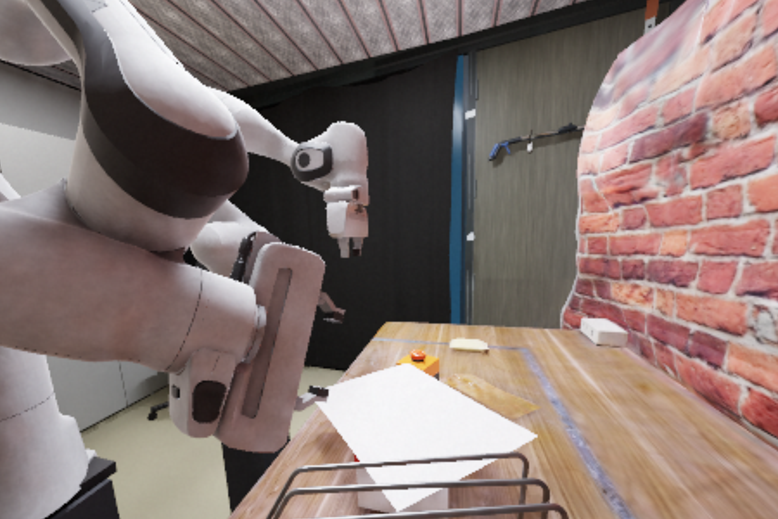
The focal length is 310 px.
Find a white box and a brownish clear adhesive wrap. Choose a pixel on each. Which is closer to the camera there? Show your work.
White box: at (609, 334), depth ≈ 87.6 cm
Brownish clear adhesive wrap: at (483, 393), depth ≈ 66.3 cm
Comparison: 66.3 < 87.6
Closer: brownish clear adhesive wrap
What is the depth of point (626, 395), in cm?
63.2
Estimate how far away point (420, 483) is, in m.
0.173
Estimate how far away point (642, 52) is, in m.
0.826
